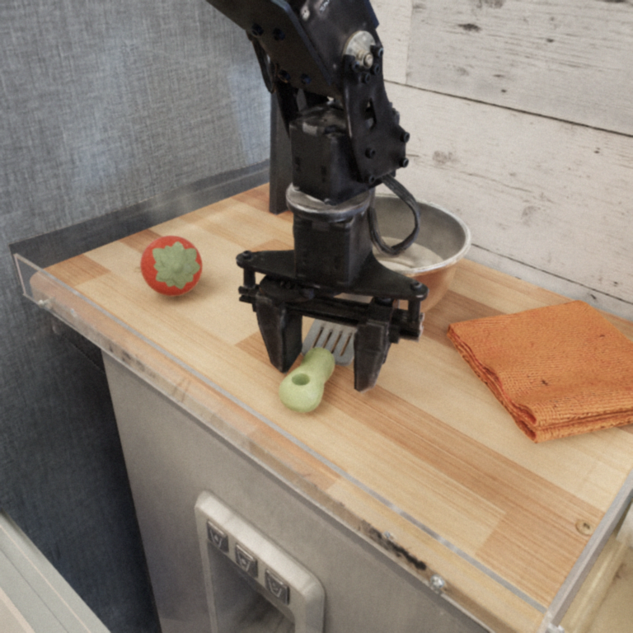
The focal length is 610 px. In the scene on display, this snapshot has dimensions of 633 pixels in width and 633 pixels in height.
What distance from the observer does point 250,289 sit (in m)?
0.334

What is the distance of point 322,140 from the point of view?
0.852 ft

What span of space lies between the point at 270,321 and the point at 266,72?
0.127 meters

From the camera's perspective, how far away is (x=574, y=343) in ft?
1.248

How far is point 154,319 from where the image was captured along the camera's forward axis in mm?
406

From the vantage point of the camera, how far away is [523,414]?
1.073ft

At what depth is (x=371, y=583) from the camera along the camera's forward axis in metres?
0.334

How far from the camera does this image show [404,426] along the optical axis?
32.7 cm

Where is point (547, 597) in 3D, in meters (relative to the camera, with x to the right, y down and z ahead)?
(0.093, 0.113, 0.247)

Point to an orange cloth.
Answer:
(513, 356)

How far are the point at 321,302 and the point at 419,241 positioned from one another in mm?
168

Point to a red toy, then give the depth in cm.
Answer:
[182, 262], 41.1 cm

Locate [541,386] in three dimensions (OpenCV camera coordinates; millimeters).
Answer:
(127, 40, 345)

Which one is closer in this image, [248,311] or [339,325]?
[339,325]

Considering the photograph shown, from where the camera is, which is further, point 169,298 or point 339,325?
point 169,298

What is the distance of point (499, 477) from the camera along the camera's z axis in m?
0.299

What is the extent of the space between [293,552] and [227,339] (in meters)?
0.139

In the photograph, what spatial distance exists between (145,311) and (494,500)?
9.89 inches

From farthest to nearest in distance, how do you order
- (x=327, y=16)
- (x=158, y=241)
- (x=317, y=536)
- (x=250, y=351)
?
(x=158, y=241)
(x=250, y=351)
(x=317, y=536)
(x=327, y=16)
